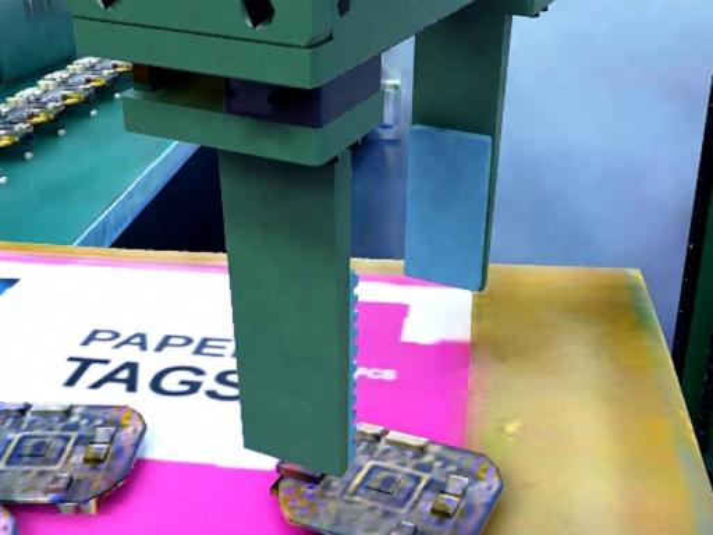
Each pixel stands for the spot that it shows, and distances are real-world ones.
Q: How far from the spot at (631, 287) is the spot at (499, 443)?
A: 0.124m.
Q: Which one is closer up, the spot at (623, 275) or the spot at (236, 138)?
A: The spot at (236, 138).
Q: How far from the camera would you say the spot at (71, 36) is?
A: 0.939m.
Q: Has the spot at (631, 287) got more than 0.25m of space between it and the camera?
A: Yes.
